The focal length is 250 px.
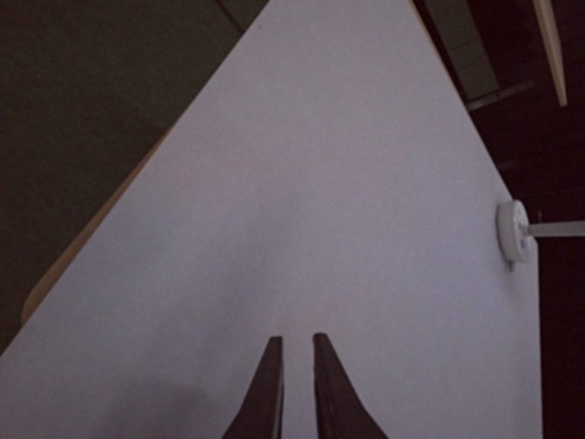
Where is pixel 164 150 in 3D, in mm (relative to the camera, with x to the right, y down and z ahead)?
(-64, -34, 126)

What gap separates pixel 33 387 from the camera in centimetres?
9.0

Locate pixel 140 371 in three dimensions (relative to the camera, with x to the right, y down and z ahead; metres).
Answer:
(-0.066, 0.066, 0.109)

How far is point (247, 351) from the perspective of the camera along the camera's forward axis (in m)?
0.140

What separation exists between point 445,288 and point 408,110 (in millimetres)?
213

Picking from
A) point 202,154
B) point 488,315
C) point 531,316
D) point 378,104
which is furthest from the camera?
point 531,316

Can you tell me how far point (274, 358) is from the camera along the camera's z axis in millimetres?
81

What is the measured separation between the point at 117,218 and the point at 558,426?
1717mm

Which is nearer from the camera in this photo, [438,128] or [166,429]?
[166,429]

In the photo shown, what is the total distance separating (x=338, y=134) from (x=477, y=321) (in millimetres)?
330

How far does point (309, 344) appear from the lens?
0.546ft

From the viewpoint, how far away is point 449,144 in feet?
1.180

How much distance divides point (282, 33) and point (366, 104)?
0.100 meters

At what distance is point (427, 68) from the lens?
343mm

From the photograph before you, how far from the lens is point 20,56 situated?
0.527 metres

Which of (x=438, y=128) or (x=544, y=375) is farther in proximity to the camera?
(x=544, y=375)

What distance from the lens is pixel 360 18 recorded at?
0.252m
